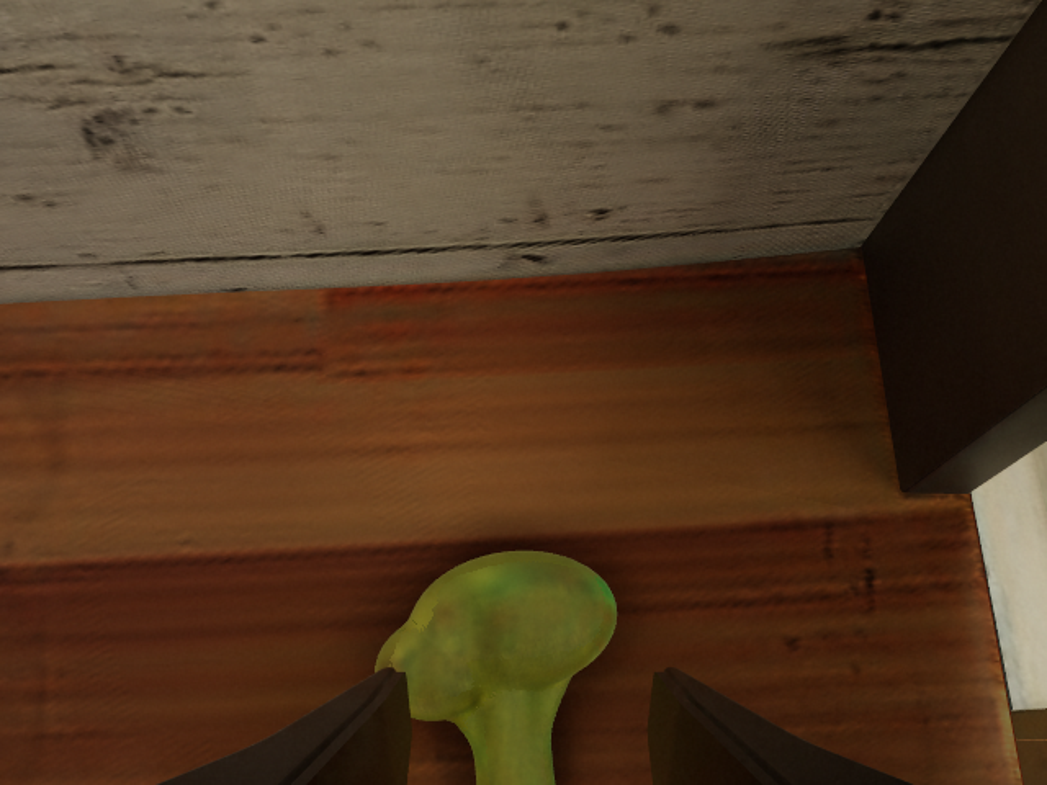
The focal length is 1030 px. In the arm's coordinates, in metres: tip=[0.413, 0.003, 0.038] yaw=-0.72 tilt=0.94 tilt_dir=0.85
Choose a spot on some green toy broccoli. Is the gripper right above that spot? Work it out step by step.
Green toy broccoli: pixel (481, 648)
Spot straight below the gripper: (525, 702)
Gap right in the image ≈ -0.007 m
Gap up in the image ≈ 0.008 m
Image right, in the arm's axes = (cos(yaw), sin(yaw)) = (cos(-0.72), sin(-0.72)) = (0.752, -0.659)
Image up, in the arm's axes = (-sin(yaw), cos(yaw)) = (0.659, 0.752)
Move = gap right × image right + gap up × image up = -0.007 × (0.752, -0.659) + 0.008 × (0.659, 0.752) = (0.000, 0.011) m
Target = tip + move = (0.413, 0.003) + (0.000, 0.011) = (0.413, 0.014) m
Length of the move = √(0.000² + 0.011²) = 0.011 m
Lined up (within 0.02 m)? 0.011 < 0.02, so yes
